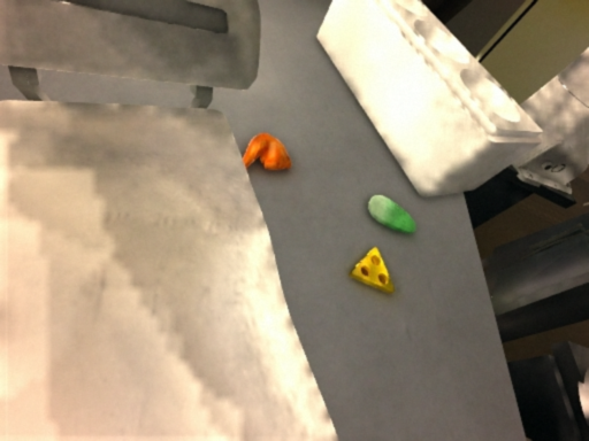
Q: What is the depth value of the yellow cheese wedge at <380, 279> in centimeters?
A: about 33.6 cm
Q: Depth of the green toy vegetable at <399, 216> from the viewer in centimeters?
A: about 39.4 cm
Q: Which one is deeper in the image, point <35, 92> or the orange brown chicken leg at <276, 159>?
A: the orange brown chicken leg at <276, 159>
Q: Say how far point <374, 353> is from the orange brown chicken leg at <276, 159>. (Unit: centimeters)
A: about 22.8 cm
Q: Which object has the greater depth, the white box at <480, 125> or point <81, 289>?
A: the white box at <480, 125>
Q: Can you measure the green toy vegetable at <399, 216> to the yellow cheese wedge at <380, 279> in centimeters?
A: about 10.0 cm
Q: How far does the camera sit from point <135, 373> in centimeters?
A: about 13.8 cm
